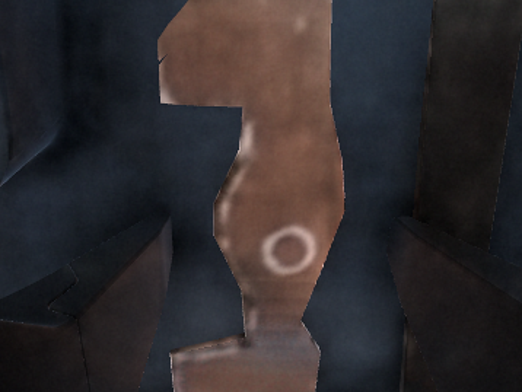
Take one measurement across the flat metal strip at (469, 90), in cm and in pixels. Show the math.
Real size ≈ 2.0 cm
Edges: (424, 84), (511, 97)
Size in pixels = sqrt((511 - 424)^2 + (97 - 84)^2) = 88 px
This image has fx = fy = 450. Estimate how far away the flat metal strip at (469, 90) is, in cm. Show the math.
Depth = focal length * real size / size in pixels = 450 * 2.0 / 88 = 10.2 cm
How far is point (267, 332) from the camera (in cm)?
12.0
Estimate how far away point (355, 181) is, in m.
0.107
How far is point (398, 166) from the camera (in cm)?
10.6
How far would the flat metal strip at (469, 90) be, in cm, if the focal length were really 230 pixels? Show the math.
Depth = focal length * real size / size in pixels = 230 * 2.0 / 88 = 5.2 cm
